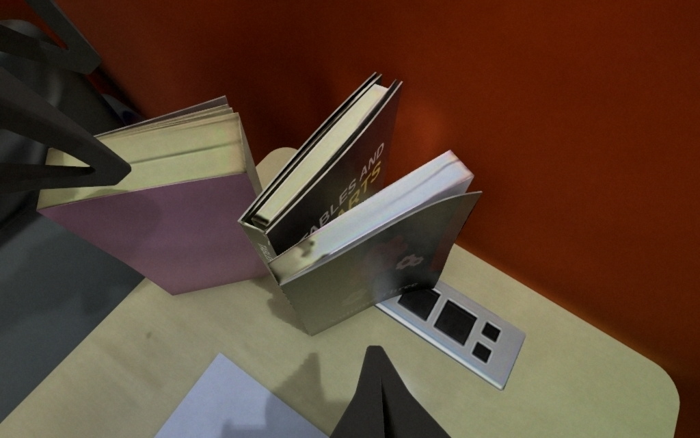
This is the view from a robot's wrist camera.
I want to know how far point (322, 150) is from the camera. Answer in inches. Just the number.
8.2
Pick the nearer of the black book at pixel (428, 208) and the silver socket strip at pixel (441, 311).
black book
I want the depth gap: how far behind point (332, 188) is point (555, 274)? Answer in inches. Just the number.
5.2
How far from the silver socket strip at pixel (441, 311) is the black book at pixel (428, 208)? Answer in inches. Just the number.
8.0
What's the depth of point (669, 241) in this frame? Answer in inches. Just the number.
9.7
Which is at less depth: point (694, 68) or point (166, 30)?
point (694, 68)
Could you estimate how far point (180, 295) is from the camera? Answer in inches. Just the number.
14.8
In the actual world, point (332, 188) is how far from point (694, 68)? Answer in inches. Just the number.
7.8
